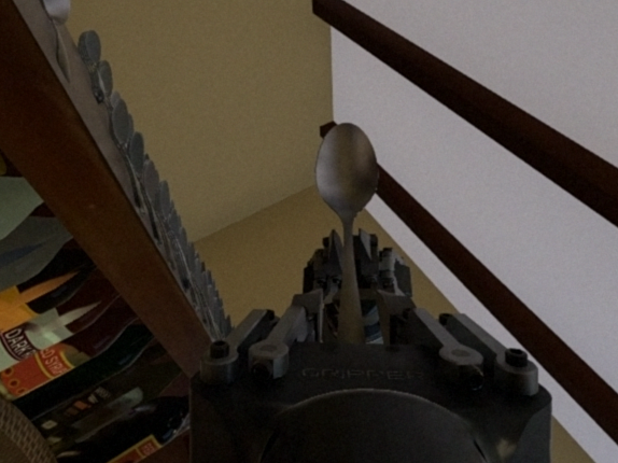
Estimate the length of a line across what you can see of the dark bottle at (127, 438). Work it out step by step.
Real size: about 7.8 cm
Edge pixels: (116, 420), (140, 459)
Size in the image = sqrt((140 - 116)^2 + (459 - 420)^2) = 46 px
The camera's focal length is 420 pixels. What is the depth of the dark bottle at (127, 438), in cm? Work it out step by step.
Depth = focal length * real size / size in the image = 420 * 7.8 / 46 = 71.2 cm
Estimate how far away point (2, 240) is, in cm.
44.5
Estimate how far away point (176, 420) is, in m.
0.741
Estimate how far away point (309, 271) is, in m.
0.357
